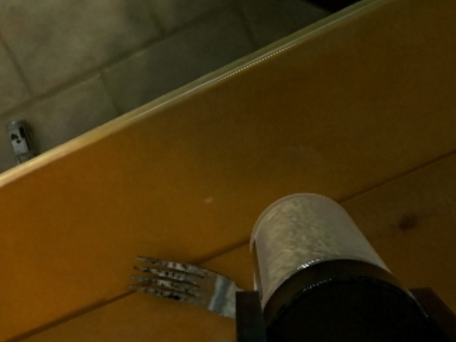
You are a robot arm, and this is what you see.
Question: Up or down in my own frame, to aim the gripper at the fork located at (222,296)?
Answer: It's down.

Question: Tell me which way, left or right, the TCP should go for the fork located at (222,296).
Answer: Looks like left.

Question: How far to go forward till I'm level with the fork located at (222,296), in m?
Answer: I'd say 0.128 metres.

